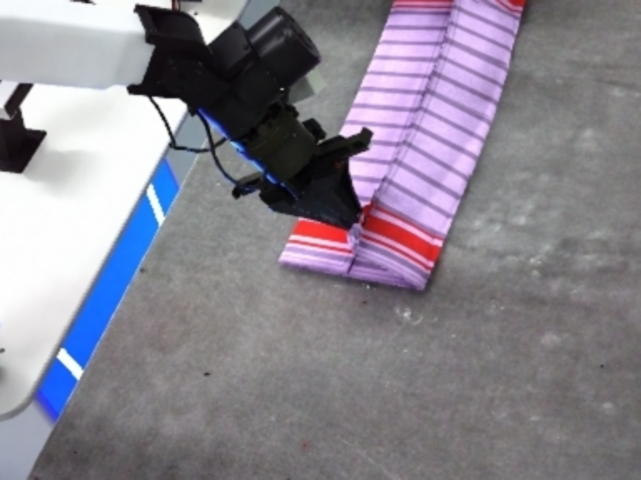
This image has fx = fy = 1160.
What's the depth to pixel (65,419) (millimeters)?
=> Seen from the camera, pixel (65,419) lies at a depth of 1107 millimetres.
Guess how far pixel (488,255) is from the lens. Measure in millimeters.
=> The distance from the camera to pixel (488,255) is 1121 millimetres.
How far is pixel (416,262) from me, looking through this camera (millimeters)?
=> The range from the camera to pixel (416,262) is 1114 millimetres.
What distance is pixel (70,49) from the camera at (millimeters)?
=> Pixel (70,49) appears at a camera distance of 908 millimetres.
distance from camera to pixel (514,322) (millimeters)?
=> The range from the camera to pixel (514,322) is 1065 millimetres.
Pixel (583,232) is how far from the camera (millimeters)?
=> Pixel (583,232) sits 1114 millimetres from the camera.
